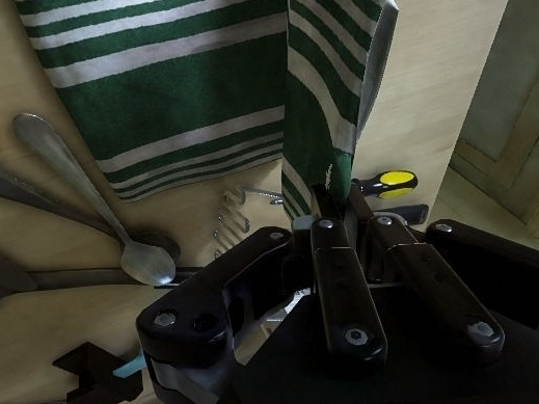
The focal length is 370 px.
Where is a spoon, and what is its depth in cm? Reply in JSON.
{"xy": [155, 266], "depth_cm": 33.7}
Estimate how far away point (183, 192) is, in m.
0.330
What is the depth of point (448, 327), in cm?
7.7
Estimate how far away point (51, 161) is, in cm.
25.9
